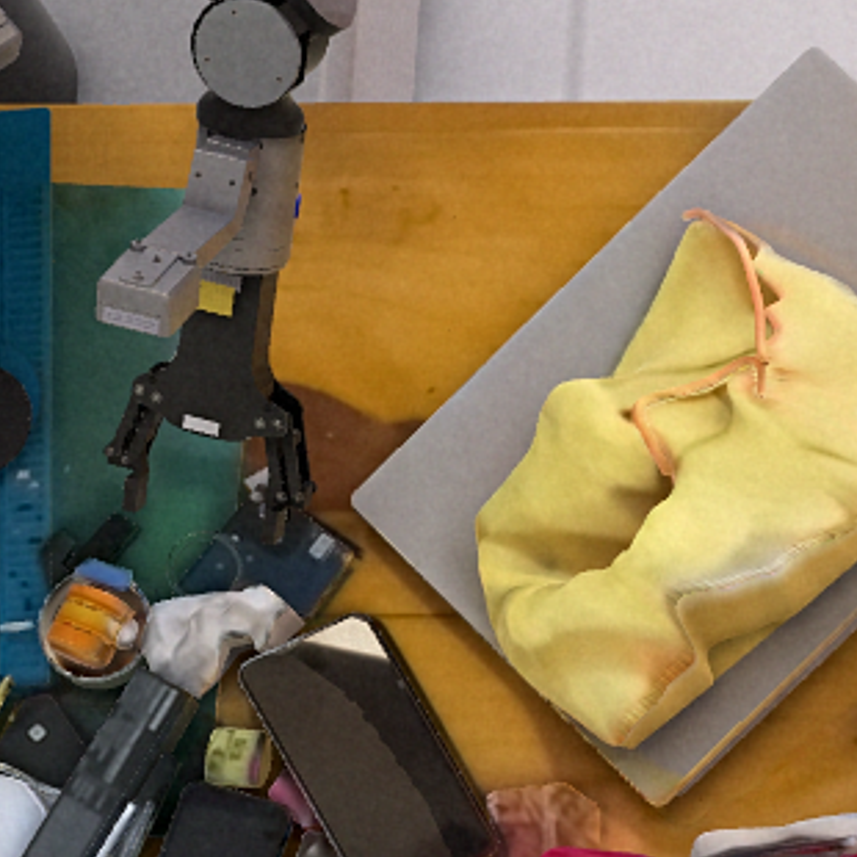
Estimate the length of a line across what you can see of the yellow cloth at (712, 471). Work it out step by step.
Actual size ≈ 27.2 cm
Opposite edges: (546, 696), (849, 287)
Size in the image = √((849 - 546)² + (696 - 287)²) = 509 px
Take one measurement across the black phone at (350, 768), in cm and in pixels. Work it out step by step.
Actual size ≈ 8.0 cm
Opposite edges: (304, 795), (430, 723)
Size in the image = √((430 - 304)² + (795 - 723)²) = 145 px
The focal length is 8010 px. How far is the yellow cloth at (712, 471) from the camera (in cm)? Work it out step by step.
Depth = focal length · actual size / size in the image = 8010 · 27.2 / 509 = 428.0 cm
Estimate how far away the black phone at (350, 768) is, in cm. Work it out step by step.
Depth = focal length · actual size / size in the image = 8010 · 8.0 / 145 = 441.9 cm
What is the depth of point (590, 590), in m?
4.222
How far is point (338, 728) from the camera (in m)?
4.336
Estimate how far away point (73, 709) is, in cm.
439.9
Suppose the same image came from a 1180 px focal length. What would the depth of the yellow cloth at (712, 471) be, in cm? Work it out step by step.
Depth = focal length · actual size / size in the image = 1180 · 27.2 / 509 = 63.1 cm
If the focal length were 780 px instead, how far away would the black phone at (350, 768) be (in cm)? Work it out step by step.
Depth = focal length · actual size / size in the image = 780 · 8.0 / 145 = 43.0 cm
